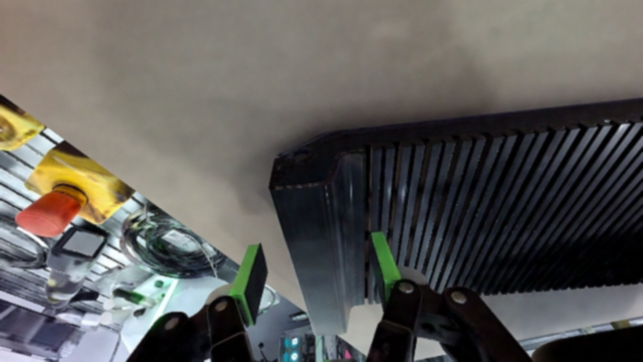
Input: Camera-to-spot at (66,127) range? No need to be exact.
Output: About 0.15 metres.
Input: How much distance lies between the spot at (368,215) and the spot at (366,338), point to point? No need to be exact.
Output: About 0.26 metres.
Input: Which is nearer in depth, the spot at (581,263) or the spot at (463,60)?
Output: The spot at (463,60).
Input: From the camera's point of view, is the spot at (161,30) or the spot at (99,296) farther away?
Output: The spot at (99,296).
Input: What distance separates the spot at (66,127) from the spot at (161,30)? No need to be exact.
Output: About 0.09 metres.
